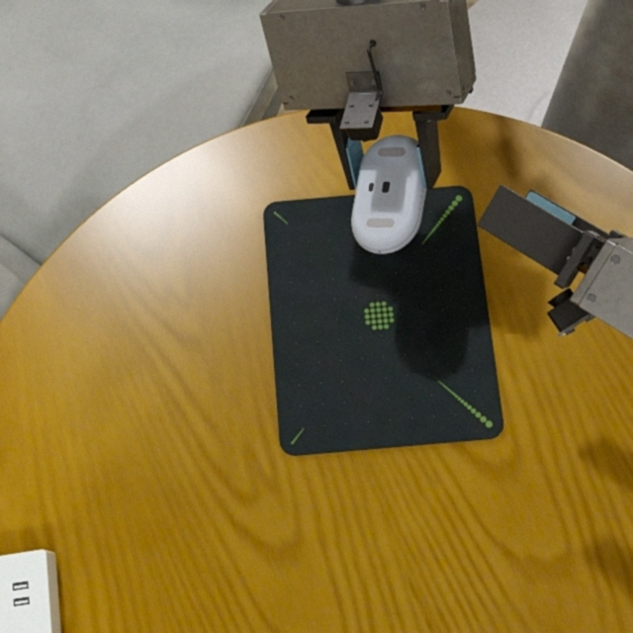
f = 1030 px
Q1. What distance is the white computer mouse at pixel <385, 194> from the camera at? A rough figure will do. Use a full sentence.
A1. The picture puts the white computer mouse at pixel <385, 194> at a depth of 0.85m.

Q2. I'd like to know the distance between the point at <433, 162> and the white computer mouse at pixel <385, 194>. A rough figure will do. Use a full sentence.
A2. The point at <433, 162> and the white computer mouse at pixel <385, 194> are 0.05m apart.

Q3. Please tell me whether the point at <32, 254> or the point at <315, 323> is farther from the camera. Use a full sentence.
A3. Between the point at <32, 254> and the point at <315, 323>, the one lying at greater depth is the point at <32, 254>.

